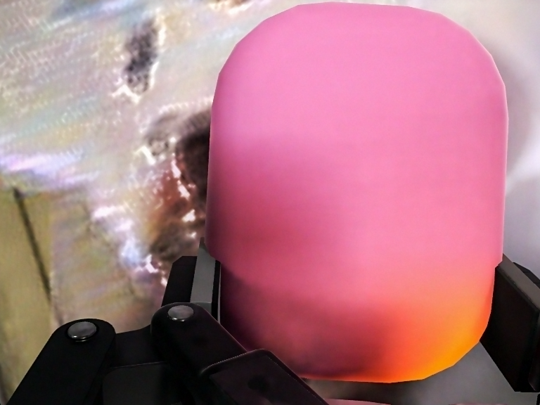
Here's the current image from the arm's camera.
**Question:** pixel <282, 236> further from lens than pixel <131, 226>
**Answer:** no

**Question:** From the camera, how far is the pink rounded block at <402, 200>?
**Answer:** 141 mm

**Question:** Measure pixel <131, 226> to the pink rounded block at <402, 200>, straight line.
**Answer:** 95 mm

